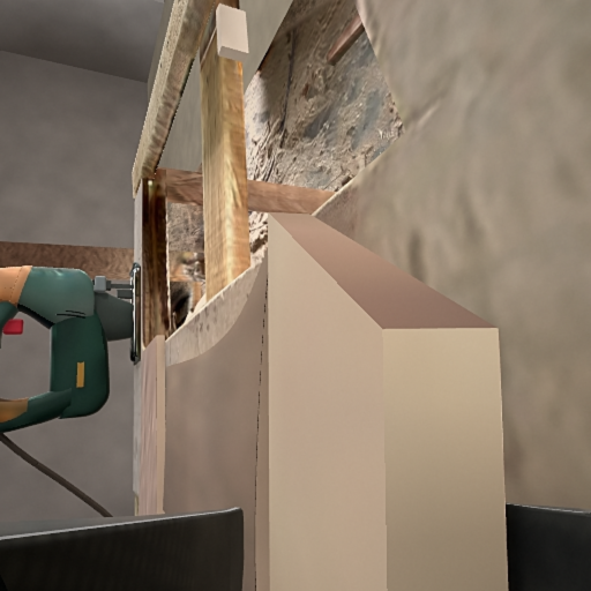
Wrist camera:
The depth offset of the black power cord at [87, 500] relative to the point at [166, 457] is 18 cm.
Of the wooden offcut at [431, 458] and the point at [308, 562], the one with the larger depth is the point at [308, 562].
The distance from the camera to the point at [159, 147] is 61 cm.
From where the picture was taken, the point at [548, 184] is about 9 cm away.
The image puts the point at [237, 343] at a depth of 22 cm.
By my estimate, the point at [453, 229] is 11 cm from the camera.
